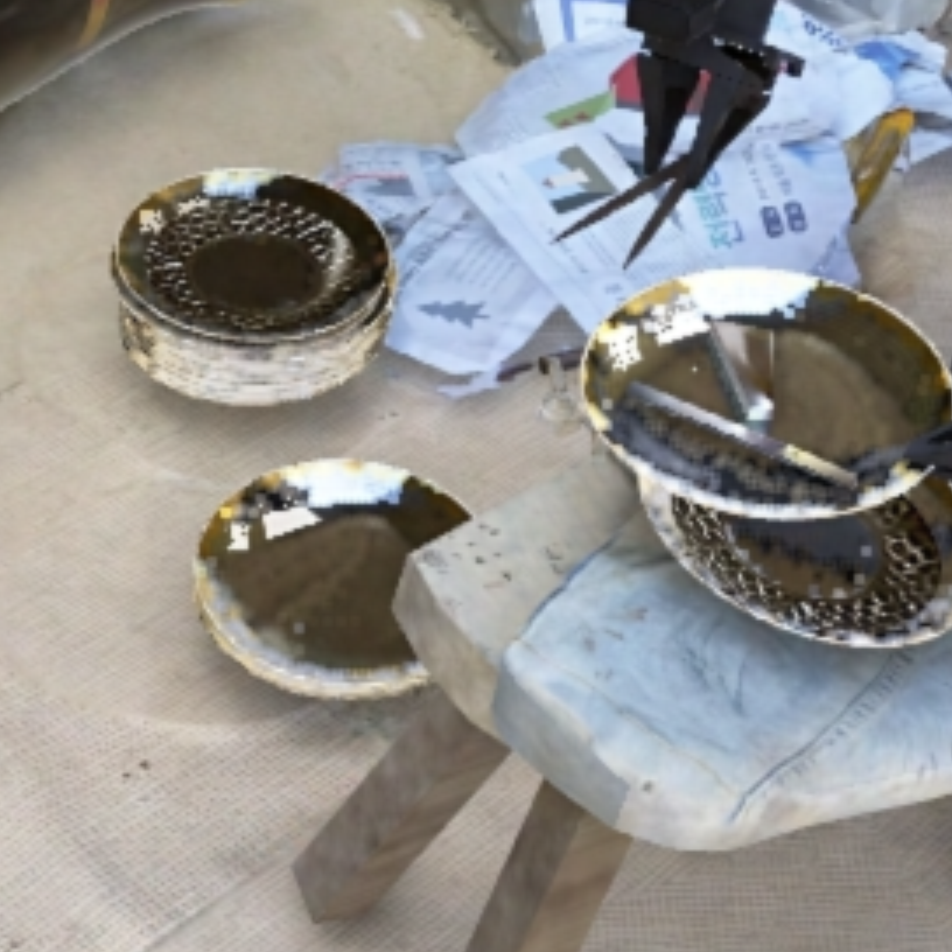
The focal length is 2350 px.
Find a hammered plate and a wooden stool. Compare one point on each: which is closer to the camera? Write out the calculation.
Hammered plate: pixel (295, 246), depth ≈ 184.9 cm
Wooden stool: pixel (337, 876), depth ≈ 141.1 cm
Compare the depths: 141.1 < 184.9
Closer to the camera: wooden stool
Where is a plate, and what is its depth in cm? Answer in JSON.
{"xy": [855, 369], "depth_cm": 133.6}
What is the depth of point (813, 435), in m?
1.295
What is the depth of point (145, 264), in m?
1.789
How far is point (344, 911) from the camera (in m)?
1.429
